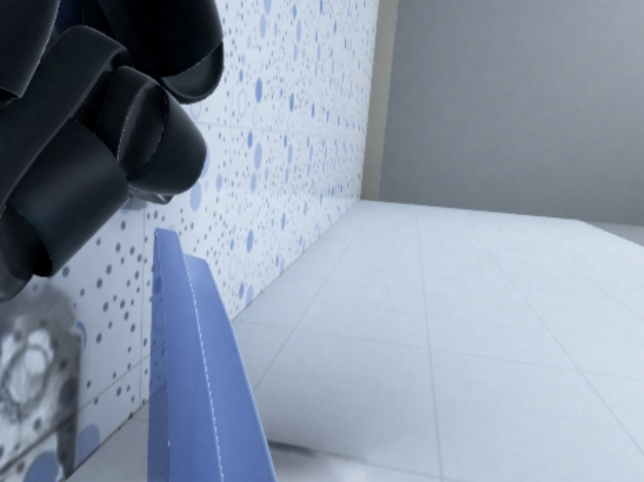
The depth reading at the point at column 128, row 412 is 646 mm.
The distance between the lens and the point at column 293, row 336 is 988 mm.
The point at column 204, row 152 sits 519 mm from the camera.
